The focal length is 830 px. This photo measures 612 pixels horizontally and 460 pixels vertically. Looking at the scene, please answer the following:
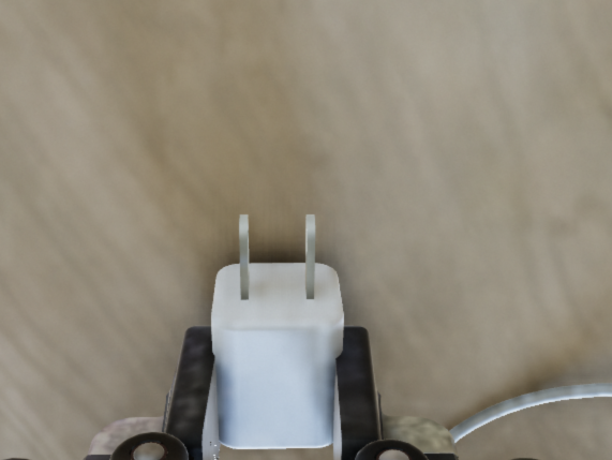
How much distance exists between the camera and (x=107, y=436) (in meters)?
0.139

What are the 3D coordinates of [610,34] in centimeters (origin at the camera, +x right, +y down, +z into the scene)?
(5.9, -3.8, 16.0)

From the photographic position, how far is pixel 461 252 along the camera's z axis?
7.03 inches

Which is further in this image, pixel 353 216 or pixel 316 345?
pixel 353 216

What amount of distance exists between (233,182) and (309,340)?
1.53 inches

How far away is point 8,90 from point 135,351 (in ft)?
0.209

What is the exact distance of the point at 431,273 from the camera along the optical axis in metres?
0.180

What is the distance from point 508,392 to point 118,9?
120mm

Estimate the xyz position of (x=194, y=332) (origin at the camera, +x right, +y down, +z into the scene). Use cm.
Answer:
(-2.2, 2.0, 16.3)

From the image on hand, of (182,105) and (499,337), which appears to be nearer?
(182,105)

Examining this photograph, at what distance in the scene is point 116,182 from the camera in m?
0.171

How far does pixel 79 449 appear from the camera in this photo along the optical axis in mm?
198

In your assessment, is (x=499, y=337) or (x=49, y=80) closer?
(x=49, y=80)

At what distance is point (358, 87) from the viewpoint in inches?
6.44

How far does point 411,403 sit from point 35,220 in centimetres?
9.4

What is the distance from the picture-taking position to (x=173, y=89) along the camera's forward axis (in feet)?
0.536

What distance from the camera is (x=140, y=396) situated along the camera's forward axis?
19.2 centimetres
